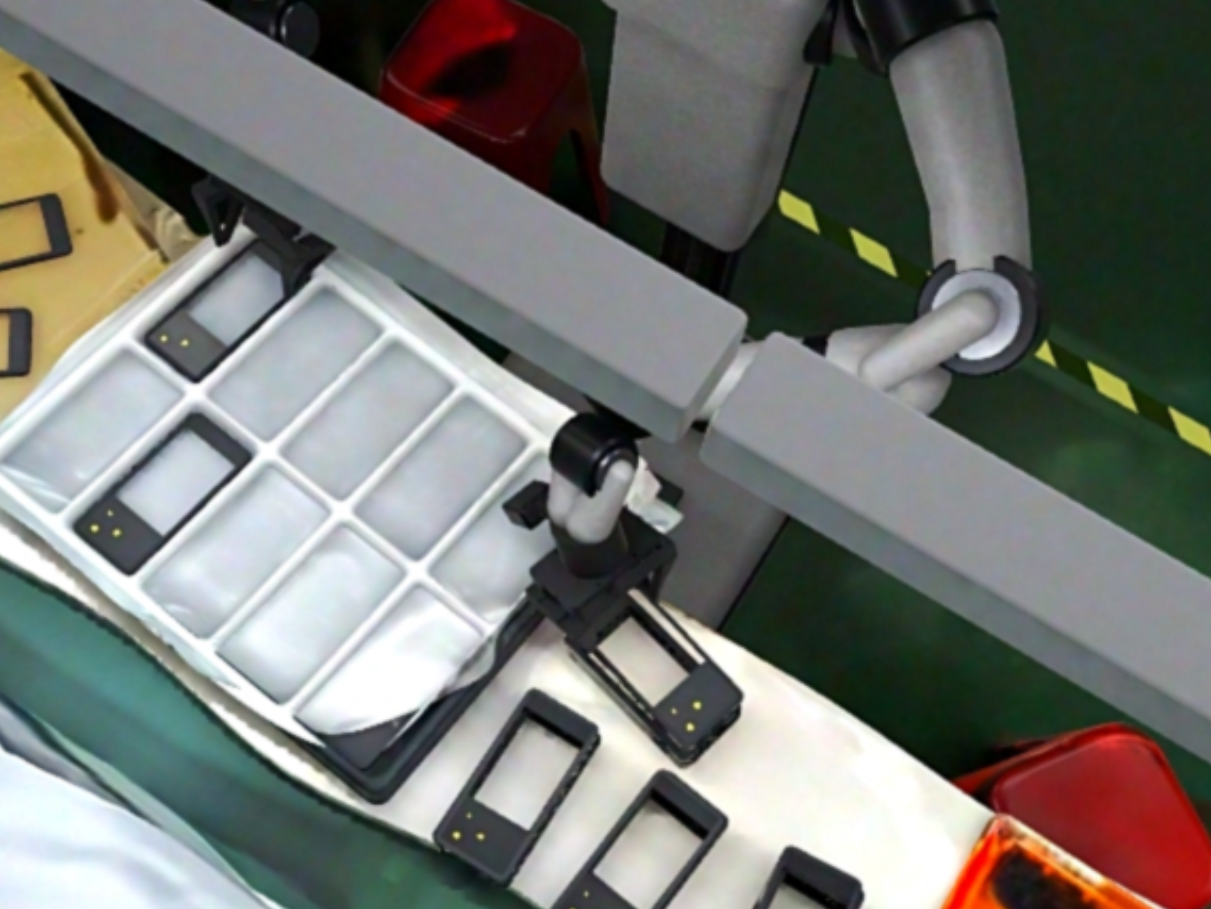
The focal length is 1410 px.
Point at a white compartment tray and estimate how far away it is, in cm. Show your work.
Location: (420, 735)
Endpoints: (176, 632), (423, 343)
Span in the image = √((423 - 176)² + (632 - 343)²) = 380 px
True span ≈ 36.8 cm
Distance = focal length · true span / span in the image = 1410 · 36.8 / 380 = 136.5 cm
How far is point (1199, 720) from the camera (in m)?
0.577
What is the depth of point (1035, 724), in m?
2.134
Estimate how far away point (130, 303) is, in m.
1.410
